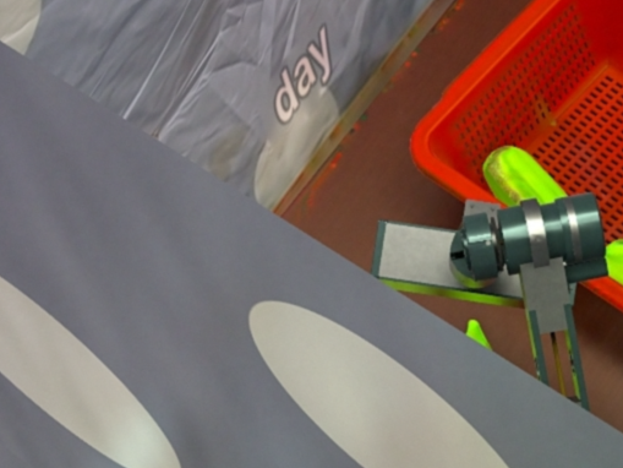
Estimate the camera's range to the surface at x=487, y=289.
A) 183cm B) 334cm
A) 183cm
Estimate the camera's range to the surface at x=468, y=221.
A) 80cm B) 169cm
B) 169cm
Estimate the camera's range to the surface at x=509, y=218.
A) 169cm B) 339cm
A) 169cm
Estimate the camera's range to the surface at x=552, y=167.
A) 83cm B) 135cm C) 218cm D) 51cm
C) 218cm
Estimate the camera's range to the surface at x=590, y=70.
A) 221cm B) 451cm C) 918cm
A) 221cm
Estimate the camera's range to the surface at x=548, y=23.
A) 2047cm B) 215cm C) 966cm D) 456cm
B) 215cm
From the surface at x=552, y=167, how far is the surface at x=590, y=70?
A) 4cm B) 6cm C) 10cm D) 17cm
C) 10cm
